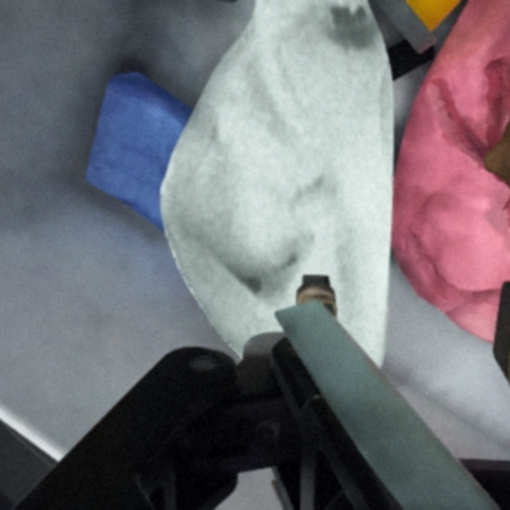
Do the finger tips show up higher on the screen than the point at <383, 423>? Yes.
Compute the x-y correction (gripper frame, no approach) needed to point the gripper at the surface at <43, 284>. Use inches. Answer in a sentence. In the end effector's frame, pointing the fingers straight at the surface at <43, 284> calls for a shift of 5.4 in to the left and 1.3 in down.
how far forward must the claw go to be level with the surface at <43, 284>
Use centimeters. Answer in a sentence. Moving straight along its axis, the tool tip reaches the level of the surface at <43, 284> after 9.2 cm.
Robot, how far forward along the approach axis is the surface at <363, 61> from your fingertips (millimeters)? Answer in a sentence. Looking down the gripper's axis, the fingertips are behind the surface at <363, 61> by 81 mm.
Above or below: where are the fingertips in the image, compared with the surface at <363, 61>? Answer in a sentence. The fingertips appear below the surface at <363, 61> in the image.
